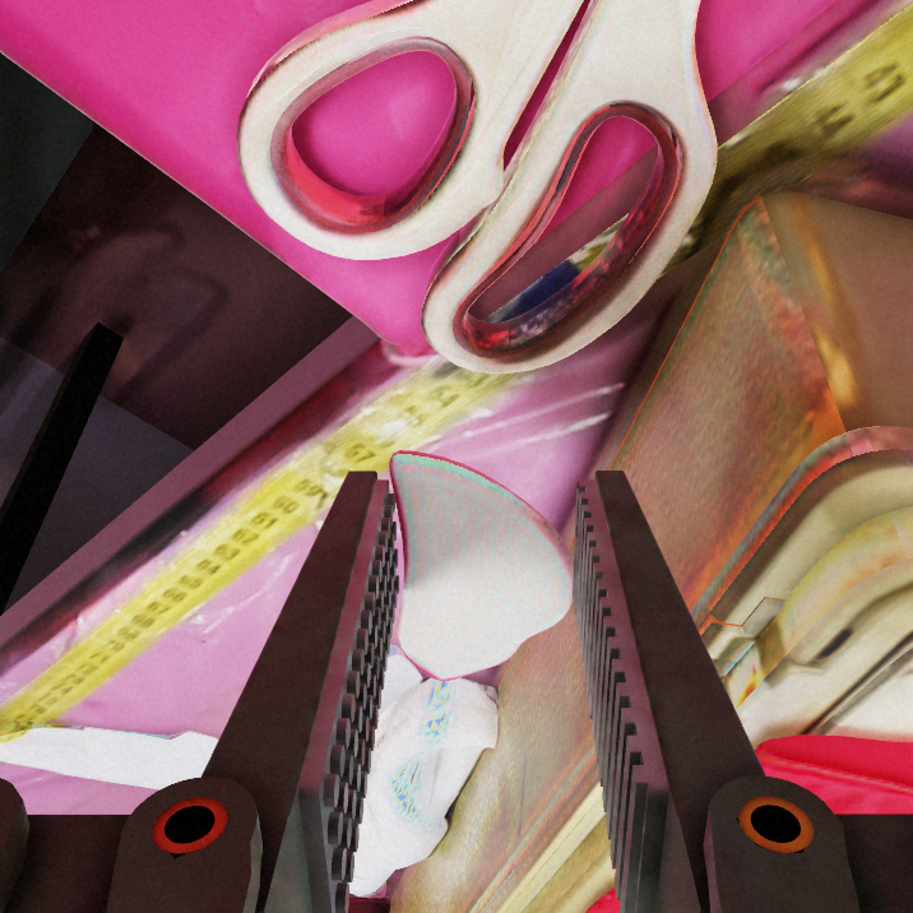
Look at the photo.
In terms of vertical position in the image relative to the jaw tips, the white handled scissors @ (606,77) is further up.
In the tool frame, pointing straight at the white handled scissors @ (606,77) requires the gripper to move up.
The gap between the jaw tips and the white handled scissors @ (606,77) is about 0.079m.
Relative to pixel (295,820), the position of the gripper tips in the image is higher.
